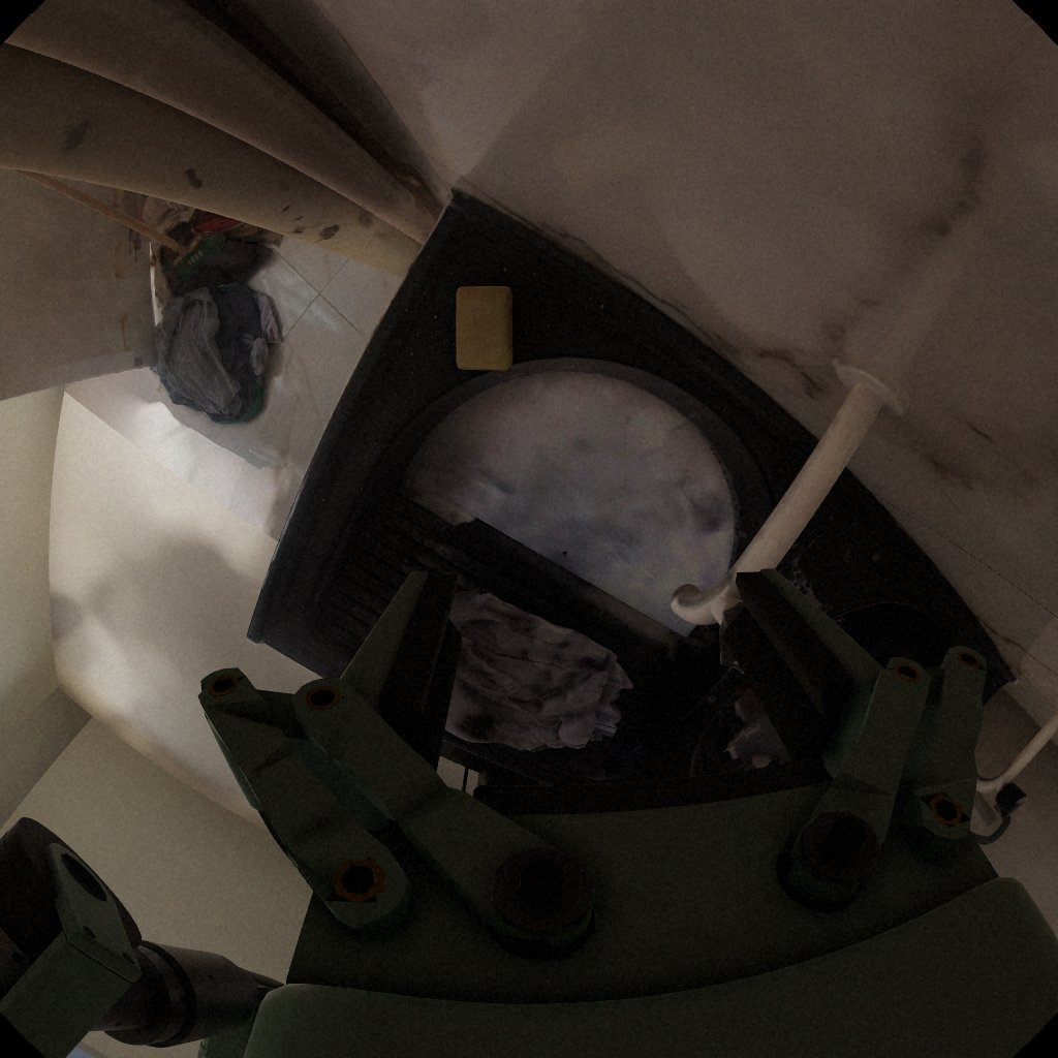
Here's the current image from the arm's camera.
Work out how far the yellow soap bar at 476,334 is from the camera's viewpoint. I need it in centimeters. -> 38.7 cm.
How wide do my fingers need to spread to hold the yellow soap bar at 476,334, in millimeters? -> 47 mm.
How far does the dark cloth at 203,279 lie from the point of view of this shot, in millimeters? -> 1027 mm.
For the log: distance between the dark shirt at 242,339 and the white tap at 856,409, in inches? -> 55.1 in.
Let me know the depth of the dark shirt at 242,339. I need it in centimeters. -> 112.2 cm.
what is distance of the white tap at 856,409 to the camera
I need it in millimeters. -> 183 mm.
